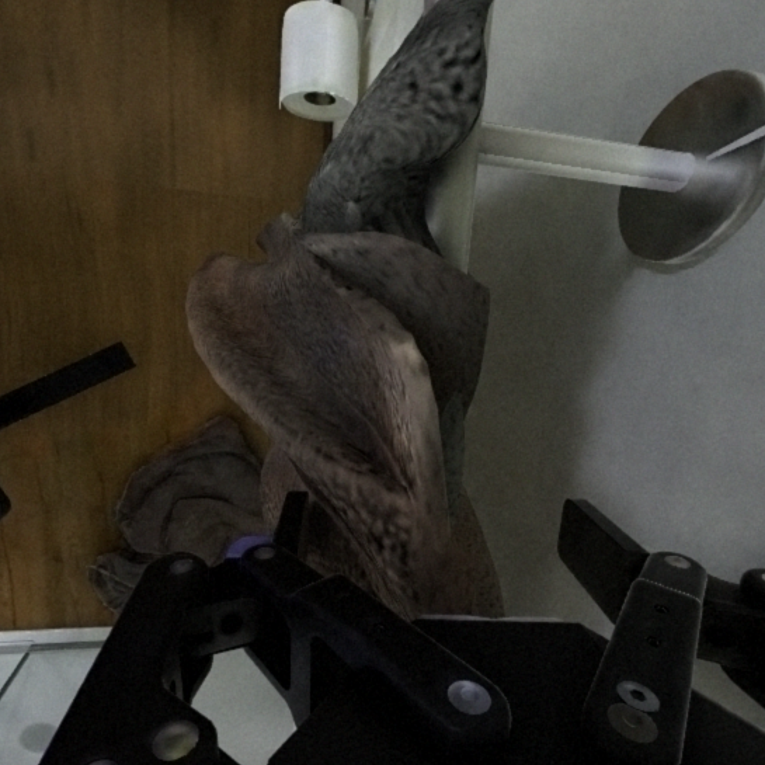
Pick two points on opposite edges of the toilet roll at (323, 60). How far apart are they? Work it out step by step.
Physical size ≈ 10.8 cm
Edges: (280, 58), (359, 62)
Size in the image = sqrt((359 - 280)^2 + (62 - 58)^2) = 79 px
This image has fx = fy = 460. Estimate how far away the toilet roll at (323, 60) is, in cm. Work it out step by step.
Distance from the camera = focal length * physical size / size in the image = 460 * 10.8 / 79 = 62.9 cm
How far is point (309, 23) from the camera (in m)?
0.601
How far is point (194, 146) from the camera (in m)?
1.088
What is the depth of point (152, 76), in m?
1.040
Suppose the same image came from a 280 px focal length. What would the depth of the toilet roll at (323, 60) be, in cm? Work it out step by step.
Distance from the camera = focal length * physical size / size in the image = 280 * 10.8 / 79 = 38.3 cm
